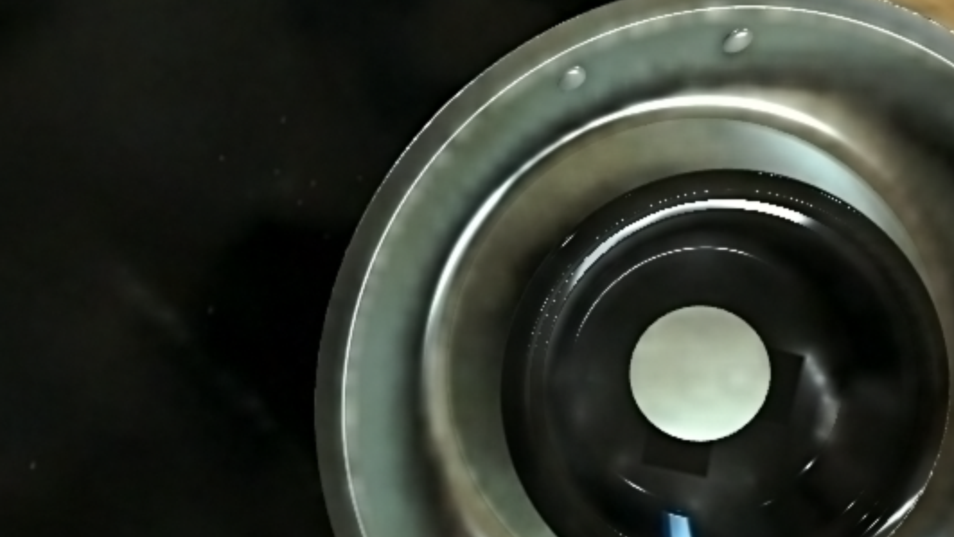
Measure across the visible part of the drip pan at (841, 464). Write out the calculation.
Physical size ≈ 18.4 cm
Opposite edges: (499, 388), (950, 388)
Size in pixels = 950 − 499 = 451 px
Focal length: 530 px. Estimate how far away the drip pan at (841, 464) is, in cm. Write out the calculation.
Distance = focal length × physical size ÷ size in pixels = 530 × 18.4 ÷ 451 = 21.6 cm
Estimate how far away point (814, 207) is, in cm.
21.3
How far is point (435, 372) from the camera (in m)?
0.237
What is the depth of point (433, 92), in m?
0.255
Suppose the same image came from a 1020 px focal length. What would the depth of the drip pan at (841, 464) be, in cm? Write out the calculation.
Distance = focal length × physical size ÷ size in pixels = 1020 × 18.4 ÷ 451 = 41.6 cm
